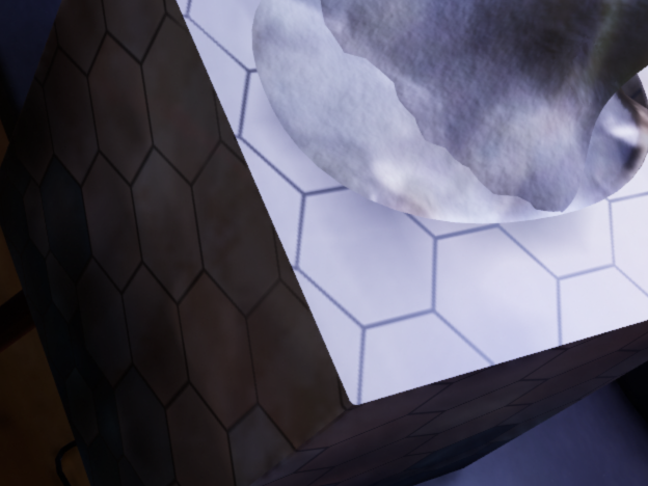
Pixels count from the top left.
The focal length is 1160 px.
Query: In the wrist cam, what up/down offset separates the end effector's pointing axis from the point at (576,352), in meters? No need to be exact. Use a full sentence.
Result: For the arm to point straight at the point at (576,352), its up/down shift in the gripper's own frame is 0.03m down.
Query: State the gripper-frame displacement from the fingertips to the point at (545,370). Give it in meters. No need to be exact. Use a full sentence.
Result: Your fingertips get to the point at (545,370) if you move the hand 0.05m to the right, 0.04m down and 0.07m forward.
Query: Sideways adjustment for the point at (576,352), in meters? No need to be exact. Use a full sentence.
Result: The lateral shift required before the jaws line up with the point at (576,352) is 0.05m to the right.
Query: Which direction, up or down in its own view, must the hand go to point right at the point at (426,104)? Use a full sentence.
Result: For the fingers to point right at the point at (426,104), the wrist-cam view says move up.
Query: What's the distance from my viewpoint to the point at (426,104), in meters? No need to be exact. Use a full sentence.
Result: The camera sees the point at (426,104) at a depth of 0.22m.
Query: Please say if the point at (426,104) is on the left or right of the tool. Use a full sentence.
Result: Horizontally, the point at (426,104) is offset from the gripper to the right.
